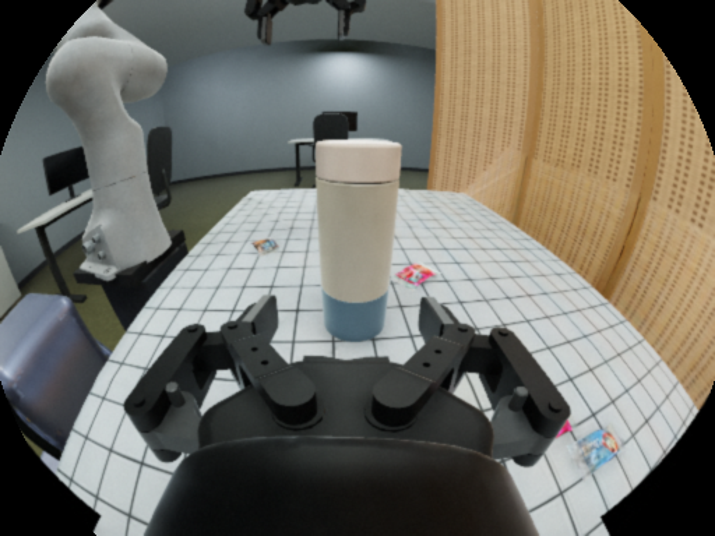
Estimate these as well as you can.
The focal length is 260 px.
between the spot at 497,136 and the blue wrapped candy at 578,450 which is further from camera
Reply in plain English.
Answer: Comparing how far the spot at 497,136 and the blue wrapped candy at 578,450 are from the camera, the farther is the spot at 497,136.
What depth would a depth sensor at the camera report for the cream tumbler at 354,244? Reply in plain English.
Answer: The estimated depth of the cream tumbler at 354,244 from the camera is 18.4 centimeters.
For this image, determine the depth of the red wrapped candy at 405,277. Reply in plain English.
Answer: Along the camera's viewing axis, the red wrapped candy at 405,277 is 32.8 centimeters out.
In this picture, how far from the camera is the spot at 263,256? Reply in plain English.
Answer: The spot at 263,256 has a depth from the camera of 38.2 centimeters.
